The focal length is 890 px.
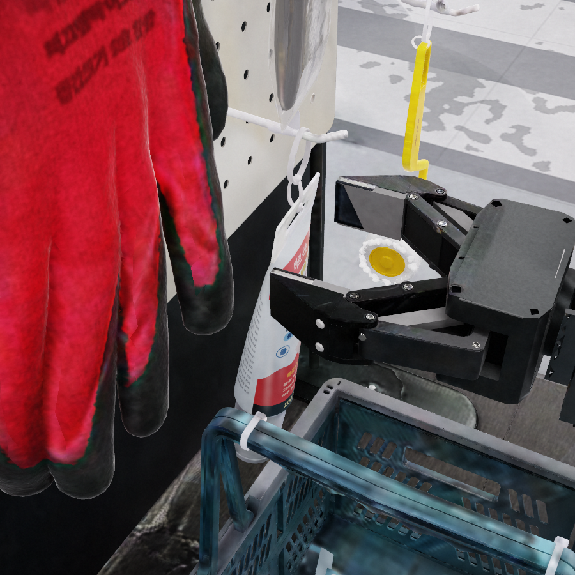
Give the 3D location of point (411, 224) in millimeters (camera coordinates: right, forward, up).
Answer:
(64, 459, 32)

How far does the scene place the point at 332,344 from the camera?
1.308 ft

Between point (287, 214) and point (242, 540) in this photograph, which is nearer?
point (287, 214)

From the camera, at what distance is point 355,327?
38.8 centimetres

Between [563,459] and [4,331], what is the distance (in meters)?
0.64

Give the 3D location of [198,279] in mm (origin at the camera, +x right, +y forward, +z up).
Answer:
(-24, 241, 2)

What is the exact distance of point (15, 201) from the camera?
0.18m

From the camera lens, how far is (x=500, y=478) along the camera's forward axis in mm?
583

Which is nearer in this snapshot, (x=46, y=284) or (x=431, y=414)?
(x=46, y=284)

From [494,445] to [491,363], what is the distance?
7.22 inches

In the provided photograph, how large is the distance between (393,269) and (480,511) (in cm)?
23.2

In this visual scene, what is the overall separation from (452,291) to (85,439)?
20.3cm

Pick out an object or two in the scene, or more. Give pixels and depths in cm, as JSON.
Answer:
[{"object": "blue shopping basket", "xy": [388, 550], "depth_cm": 68.2}]

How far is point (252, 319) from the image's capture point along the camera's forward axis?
0.48 m

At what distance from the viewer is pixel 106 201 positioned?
8.17 inches

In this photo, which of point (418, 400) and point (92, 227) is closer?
point (92, 227)

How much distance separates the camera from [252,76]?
0.52 metres

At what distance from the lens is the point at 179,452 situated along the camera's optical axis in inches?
28.61
